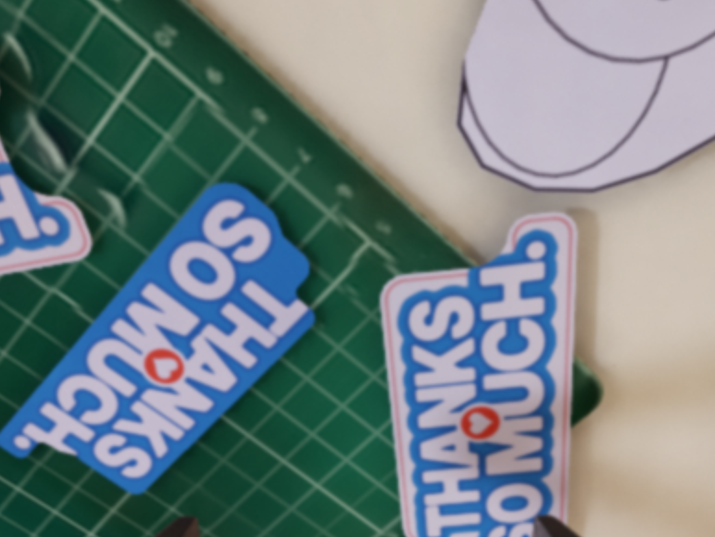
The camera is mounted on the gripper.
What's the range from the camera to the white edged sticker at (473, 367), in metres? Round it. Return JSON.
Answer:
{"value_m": 0.13}
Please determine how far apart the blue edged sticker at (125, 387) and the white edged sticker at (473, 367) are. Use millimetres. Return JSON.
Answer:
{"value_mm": 73}
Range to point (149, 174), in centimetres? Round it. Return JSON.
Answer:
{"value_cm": 12}
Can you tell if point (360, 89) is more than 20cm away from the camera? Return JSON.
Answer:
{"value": false}
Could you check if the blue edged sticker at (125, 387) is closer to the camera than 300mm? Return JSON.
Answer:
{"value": true}
